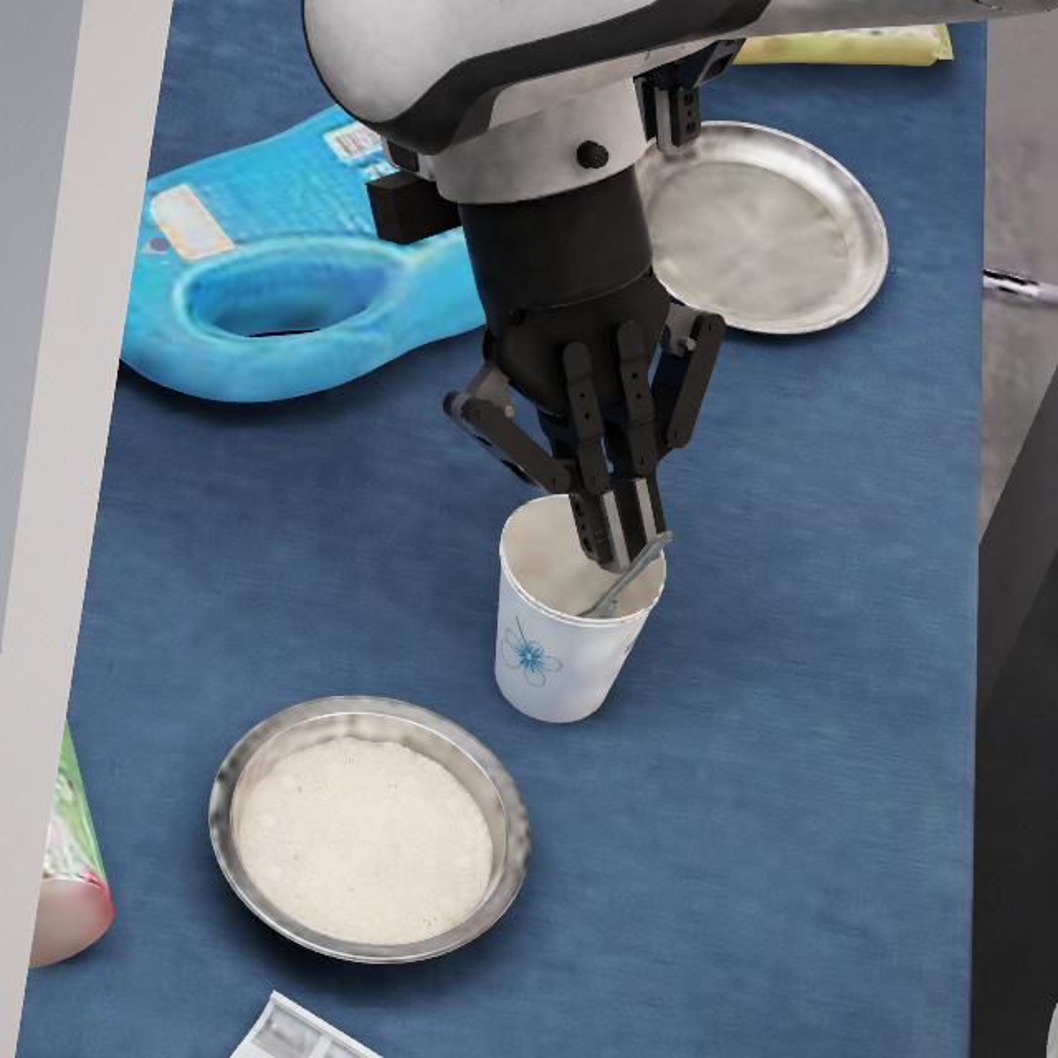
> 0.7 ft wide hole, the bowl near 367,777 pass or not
Yes
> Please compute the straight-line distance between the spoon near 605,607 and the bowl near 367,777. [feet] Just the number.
0.4
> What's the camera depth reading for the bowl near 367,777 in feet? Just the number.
5.8
